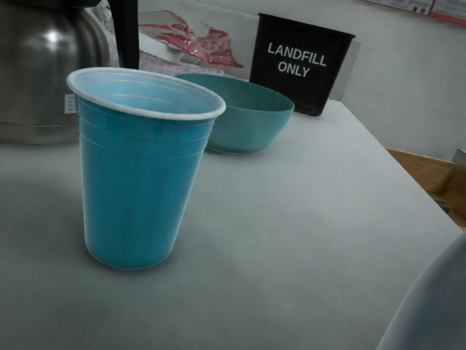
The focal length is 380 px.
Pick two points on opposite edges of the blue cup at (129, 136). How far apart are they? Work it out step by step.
Actual span ≈ 13.0 cm
Edge pixels: (87, 248), (154, 72)
Apparent span = √((154 - 87)² + (248 - 72)²) = 188 px
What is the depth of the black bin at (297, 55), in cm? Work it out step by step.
Actual span ≈ 16.9 cm
Edge pixels: (252, 56), (337, 76)
Apparent span = √((337 - 252)² + (76 - 56)²) = 87 px
Depth = focal length × actual span / apparent span = 380 × 16.9 / 87 = 73.8 cm
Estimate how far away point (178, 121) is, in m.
0.20
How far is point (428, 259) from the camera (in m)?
0.35
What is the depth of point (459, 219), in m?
0.88
